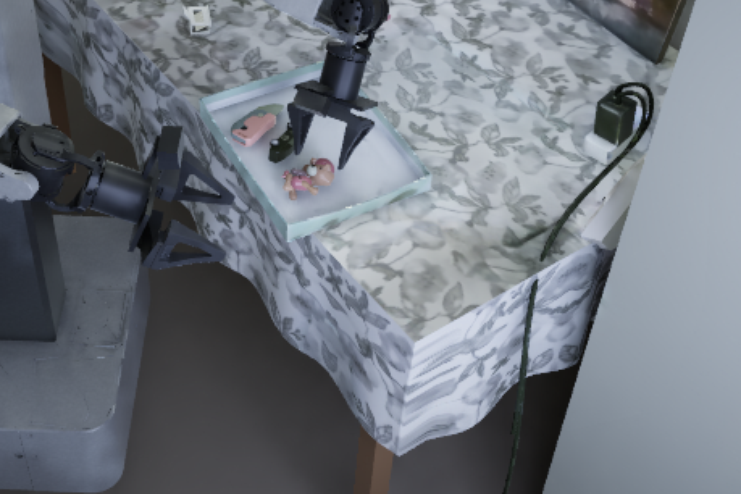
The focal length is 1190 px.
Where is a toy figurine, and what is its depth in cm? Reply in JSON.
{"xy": [322, 175], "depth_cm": 168.0}
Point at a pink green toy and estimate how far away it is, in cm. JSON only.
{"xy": [257, 123], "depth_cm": 177.0}
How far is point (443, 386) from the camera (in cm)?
162.8
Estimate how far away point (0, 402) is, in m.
2.013
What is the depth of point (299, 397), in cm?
233.8
